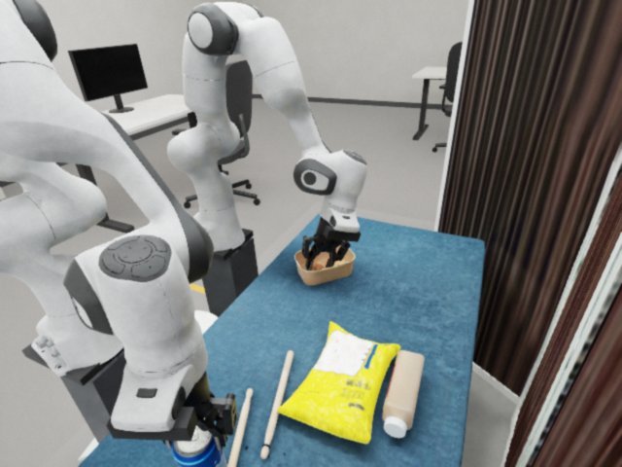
**Question:** How far back from the lens is the wooden drumstick at pixel [241, 421]? Tell me briefly.
**Answer:** Depth: 69.3 cm.

**Question:** Depth to the surface at [540, 333], please. Tell me briefly.
**Answer:** Around 121.2 cm.

**Question:** the surface at [195, 167] vs the beige drink bottle at pixel [397, 405], which is further away
Answer in a sentence.
**Answer:** I'd go with the surface at [195, 167].

**Question:** Which one's further back, the surface at [184, 132] or the surface at [466, 385]? Answer in a sentence.
**Answer:** The surface at [184, 132] lies farther out.

**Question:** Camera-to-yellow snack bag at pixel [364, 364] range? Tell me briefly.
**Answer:** Around 74.8 cm.

**Question:** The surface at [621, 329] or the surface at [549, 92]: which one is farther away from the camera? Answer in a sentence.
**Answer:** The more distant is the surface at [549, 92].

**Question:** depth from camera for the surface at [584, 27]
Answer in a sentence.
**Answer:** Its depth is about 85.0 cm.

**Question:** I'd like to know the distance between the wooden drumstick at pixel [241, 421] and the surface at [466, 385]. Answer in a sentence.
**Answer:** I get 45.2 cm.

